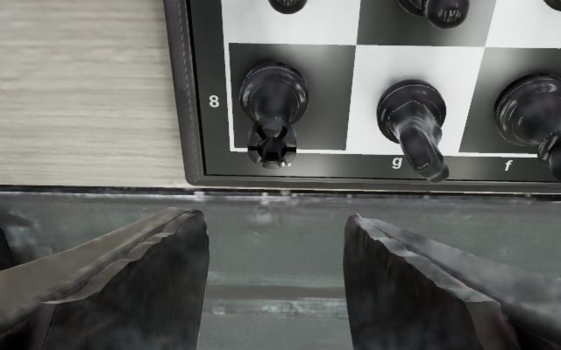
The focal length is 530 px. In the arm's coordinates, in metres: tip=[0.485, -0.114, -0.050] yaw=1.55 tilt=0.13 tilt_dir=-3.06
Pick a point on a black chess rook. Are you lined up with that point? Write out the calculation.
Black chess rook: pixel (287, 96)
Spot straight below the gripper: (278, 130)
Error right in the image ≈ 0.002 m
Error up in the image ≈ -0.001 m
Image right, in the arm's axes = (cos(yaw), sin(yaw)) = (cos(1.55), sin(1.55)) = (0.021, 1.000)
Image up, in the arm's axes = (-sin(yaw), cos(yaw)) = (-1.000, 0.021)
Move = error right · image right + error up · image up = 0.002 · (0.021, 1.000) + (-0.001) · (-1.000, 0.021) = (0.001, 0.002) m
New position = tip + move = (0.485, -0.114) + (0.001, 0.002) = (0.486, -0.112) m
Length of the move = √(0.001² + 0.002²) = 0.002 m
Lined up (within 0.02 m)? 0.002 < 0.02, so yes
